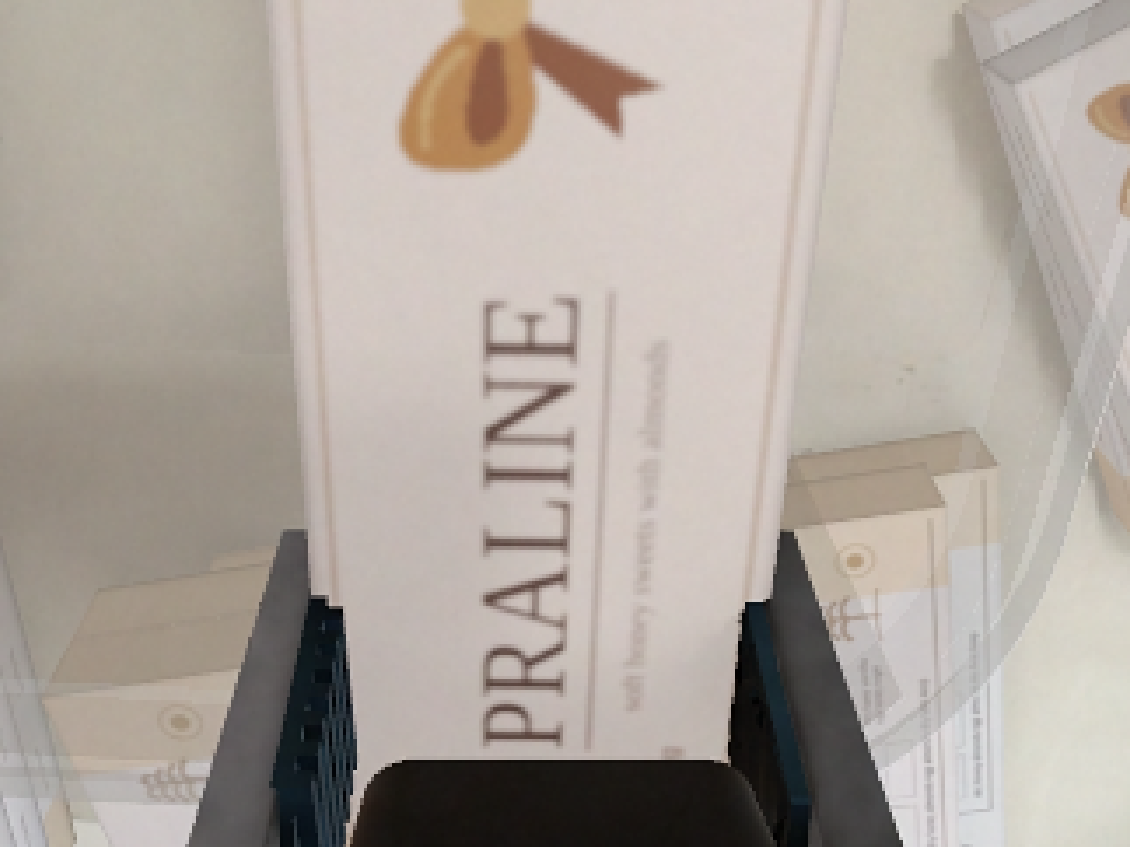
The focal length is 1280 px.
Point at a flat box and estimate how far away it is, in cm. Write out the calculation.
Location: (638, 250)
Opposite edges: (286, 262), (815, 262)
Apparent size = 815 - 286 = 529 px
True size ≈ 5.2 cm
Distance = focal length * true size / apparent size = 1280 * 5.2 / 529 = 12.6 cm
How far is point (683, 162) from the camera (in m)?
0.121
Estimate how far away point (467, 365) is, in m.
0.131
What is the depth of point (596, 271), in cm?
12.6
